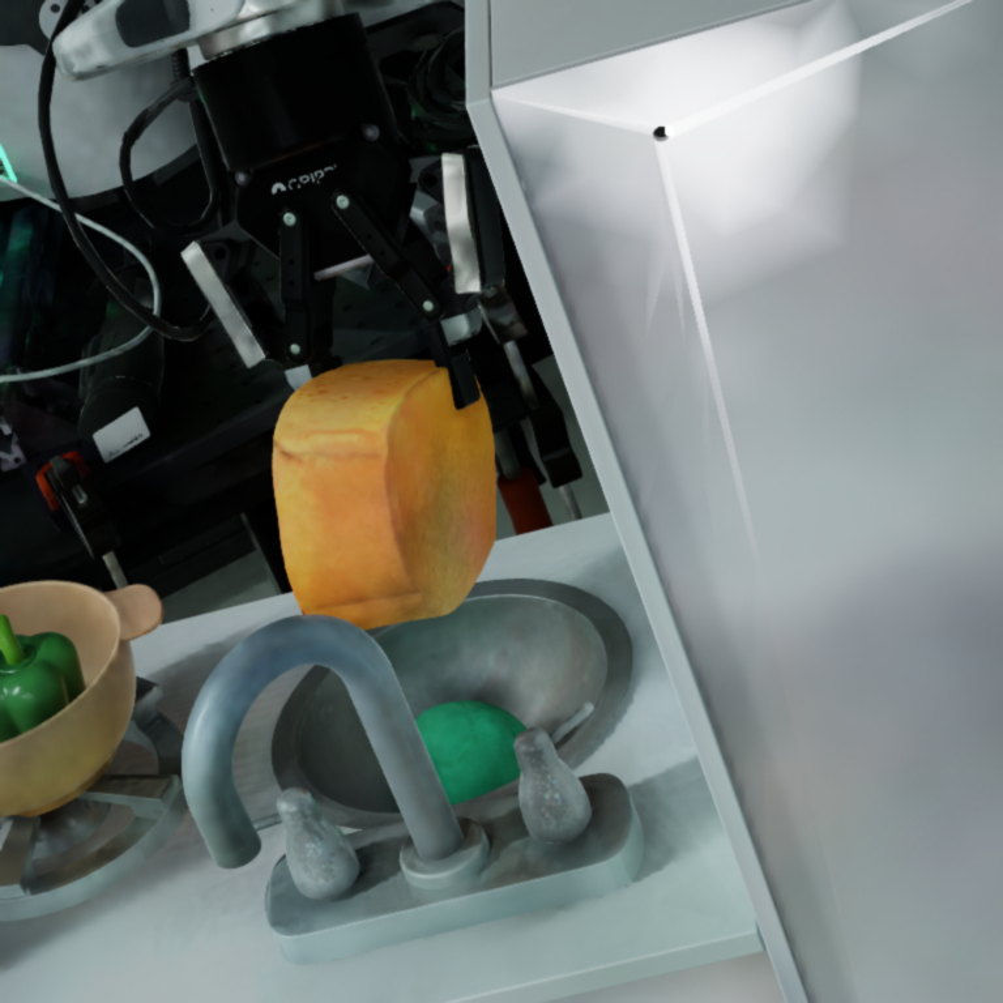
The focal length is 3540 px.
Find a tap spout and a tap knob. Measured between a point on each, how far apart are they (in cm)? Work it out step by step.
Tap spout: at (216, 796), depth ≈ 134.4 cm
Tap knob: at (323, 874), depth ≈ 143.4 cm
Difference in the image plane ≈ 5.3 cm
Depth difference = 143.4 − 134.4 = 9.0 cm
Distance = √(difference in the image plane² + depth difference²) = √(5.3² + 9.0²) = 10.4 cm
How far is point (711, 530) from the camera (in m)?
1.276
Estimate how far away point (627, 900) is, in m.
1.416
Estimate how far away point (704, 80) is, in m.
1.170
